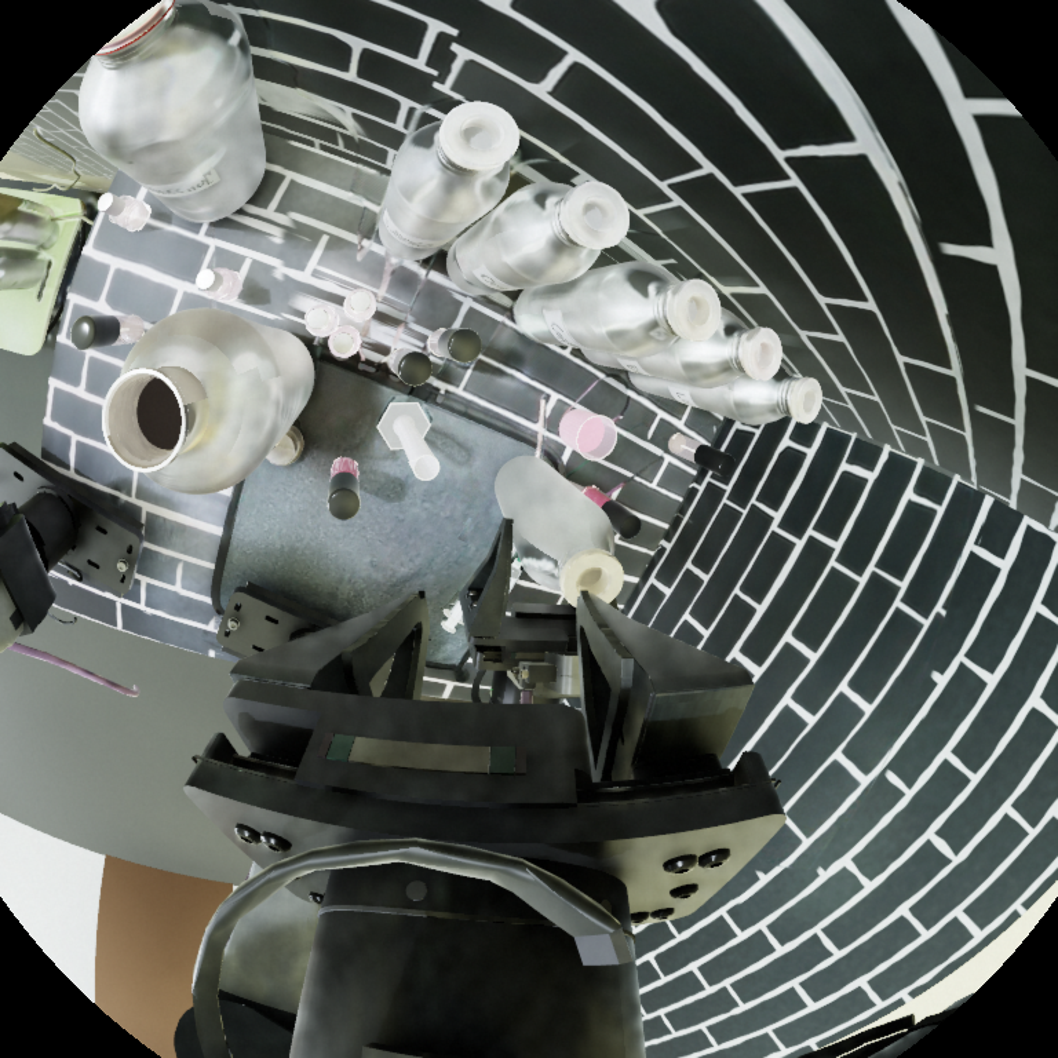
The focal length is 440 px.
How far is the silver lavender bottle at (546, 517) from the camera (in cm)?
28.1
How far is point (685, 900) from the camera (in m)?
0.069
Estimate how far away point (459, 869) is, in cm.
3.9
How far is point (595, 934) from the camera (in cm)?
3.5
